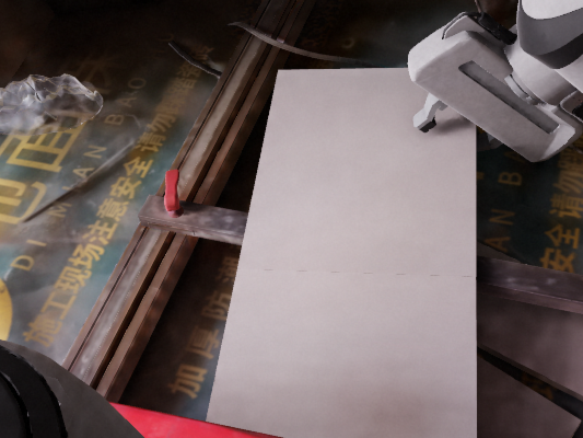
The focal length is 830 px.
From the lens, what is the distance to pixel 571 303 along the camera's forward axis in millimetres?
743

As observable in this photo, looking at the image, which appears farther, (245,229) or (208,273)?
(208,273)

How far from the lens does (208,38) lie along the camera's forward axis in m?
1.13

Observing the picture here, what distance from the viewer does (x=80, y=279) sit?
899 mm

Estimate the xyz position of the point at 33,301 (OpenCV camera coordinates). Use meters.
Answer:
(-0.275, 0.088, 0.880)

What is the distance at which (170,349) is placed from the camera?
831 millimetres

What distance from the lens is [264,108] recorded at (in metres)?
1.03

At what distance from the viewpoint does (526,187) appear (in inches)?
35.59

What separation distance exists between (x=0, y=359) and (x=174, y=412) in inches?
26.91

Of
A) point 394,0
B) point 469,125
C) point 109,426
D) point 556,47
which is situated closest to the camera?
point 109,426

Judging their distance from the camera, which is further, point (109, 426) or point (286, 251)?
point (286, 251)

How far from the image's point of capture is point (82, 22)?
3.909ft

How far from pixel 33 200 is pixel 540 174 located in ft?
1.91

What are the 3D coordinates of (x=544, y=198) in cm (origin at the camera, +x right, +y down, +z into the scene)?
(26.9, -2.2, 89.1)

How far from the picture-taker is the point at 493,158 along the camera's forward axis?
935 millimetres

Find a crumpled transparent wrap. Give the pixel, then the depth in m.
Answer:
(25, 98), 1.036 m

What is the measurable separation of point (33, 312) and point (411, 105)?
46.1 cm

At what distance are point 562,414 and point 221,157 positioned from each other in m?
0.45
